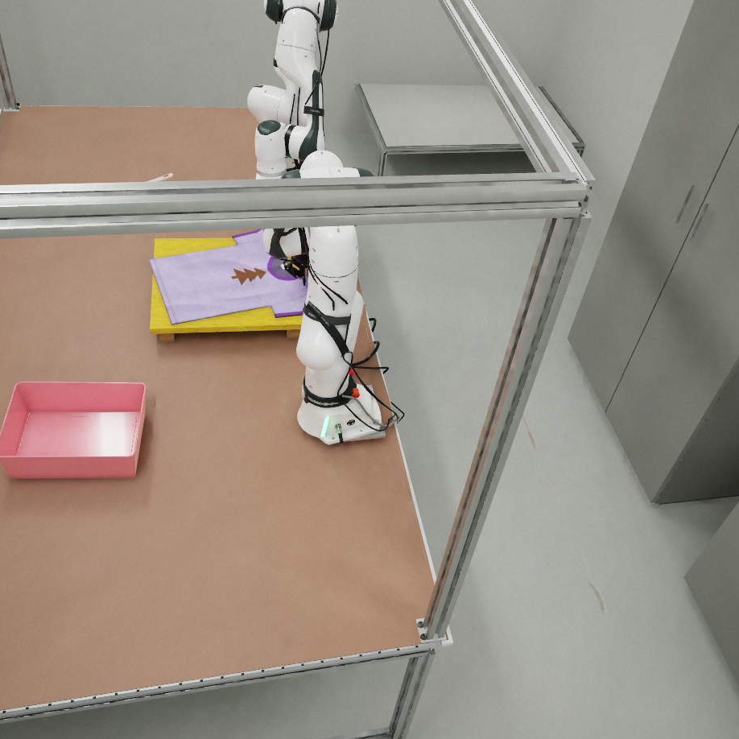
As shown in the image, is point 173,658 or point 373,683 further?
point 373,683

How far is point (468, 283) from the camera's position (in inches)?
150.35

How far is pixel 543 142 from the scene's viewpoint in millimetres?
996

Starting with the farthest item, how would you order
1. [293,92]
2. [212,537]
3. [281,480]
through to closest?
[293,92] → [281,480] → [212,537]

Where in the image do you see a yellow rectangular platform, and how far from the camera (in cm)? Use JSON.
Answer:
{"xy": [259, 319], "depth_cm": 231.1}

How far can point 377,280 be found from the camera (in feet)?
12.366

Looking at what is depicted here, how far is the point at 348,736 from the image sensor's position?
7.037ft

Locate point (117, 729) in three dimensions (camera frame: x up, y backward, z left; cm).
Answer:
(-101.8, -225.0, 71.3)

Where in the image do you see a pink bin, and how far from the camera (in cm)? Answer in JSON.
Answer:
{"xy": [82, 412], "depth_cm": 209.7}

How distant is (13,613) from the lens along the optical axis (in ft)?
5.581

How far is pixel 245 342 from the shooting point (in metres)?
2.343

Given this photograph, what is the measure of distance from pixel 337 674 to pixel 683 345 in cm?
155.6

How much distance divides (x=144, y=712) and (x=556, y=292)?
6.174 feet

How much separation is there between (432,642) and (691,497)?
5.327ft

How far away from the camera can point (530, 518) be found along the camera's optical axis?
2.891m

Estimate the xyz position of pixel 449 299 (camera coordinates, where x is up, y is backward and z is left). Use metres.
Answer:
(0.331, -3.725, -0.376)

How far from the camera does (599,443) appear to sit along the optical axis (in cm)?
317.8

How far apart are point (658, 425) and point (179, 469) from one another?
5.709 ft

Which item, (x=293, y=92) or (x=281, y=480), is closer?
(x=281, y=480)
